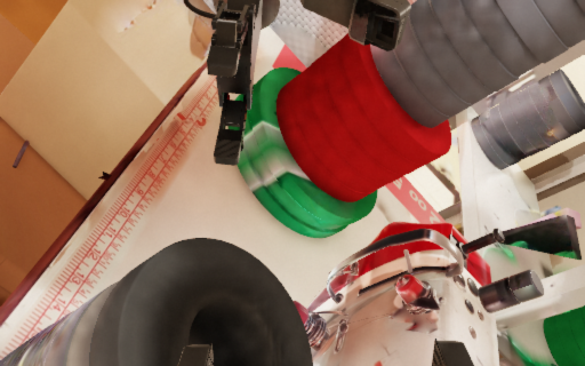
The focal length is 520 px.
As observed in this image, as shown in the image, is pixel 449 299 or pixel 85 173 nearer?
pixel 449 299

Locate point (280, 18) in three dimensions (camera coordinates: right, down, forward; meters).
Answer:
(-0.019, -0.262, 0.831)

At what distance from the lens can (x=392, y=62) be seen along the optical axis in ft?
1.70

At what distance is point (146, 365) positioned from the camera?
209mm

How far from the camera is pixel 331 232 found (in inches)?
24.97

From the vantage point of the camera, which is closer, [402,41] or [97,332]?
[97,332]

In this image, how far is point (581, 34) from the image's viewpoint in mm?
462

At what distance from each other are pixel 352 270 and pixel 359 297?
22 millimetres

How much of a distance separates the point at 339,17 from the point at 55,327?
326 millimetres

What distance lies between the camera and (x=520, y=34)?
459 mm

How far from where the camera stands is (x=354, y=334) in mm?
338

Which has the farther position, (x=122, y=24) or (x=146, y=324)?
(x=122, y=24)

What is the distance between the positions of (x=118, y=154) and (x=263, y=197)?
2.481ft

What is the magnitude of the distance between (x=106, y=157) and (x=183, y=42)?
1.274 ft

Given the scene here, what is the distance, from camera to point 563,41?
466mm

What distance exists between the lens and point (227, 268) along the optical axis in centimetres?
26.5

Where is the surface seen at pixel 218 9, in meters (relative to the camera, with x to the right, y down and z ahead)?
(-0.048, -0.114, 0.342)

